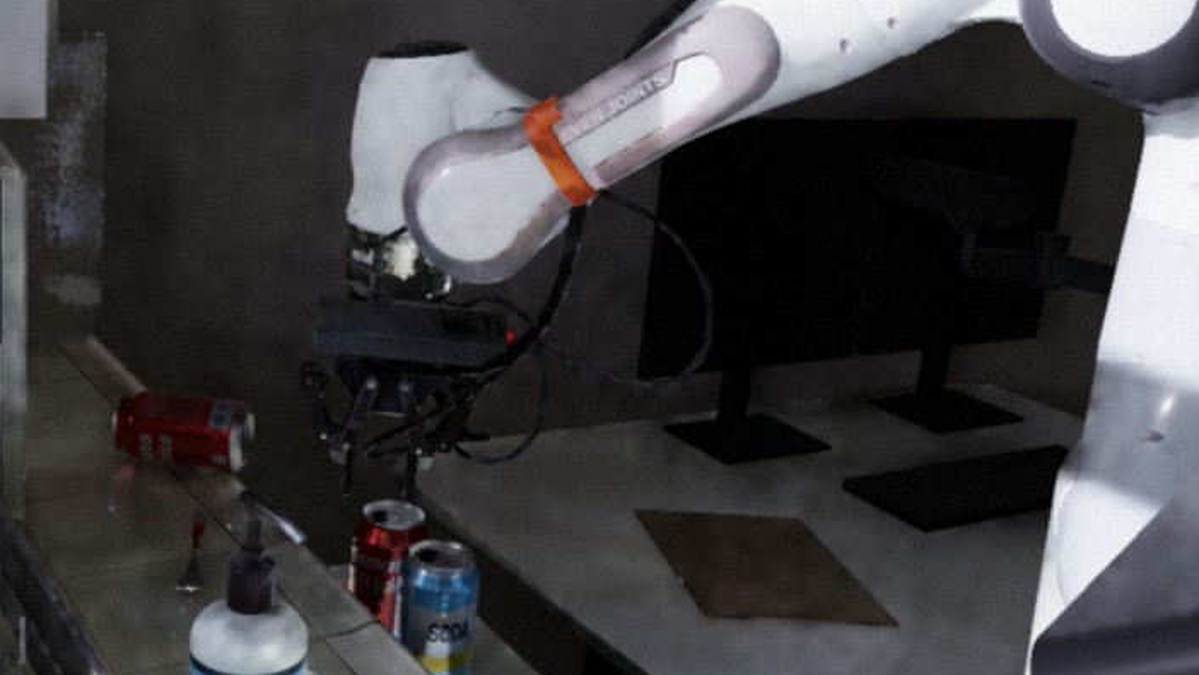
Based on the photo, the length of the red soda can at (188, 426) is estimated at 0.13 m.
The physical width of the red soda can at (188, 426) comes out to 0.06 m.
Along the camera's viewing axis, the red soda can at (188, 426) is 1.30 m out.
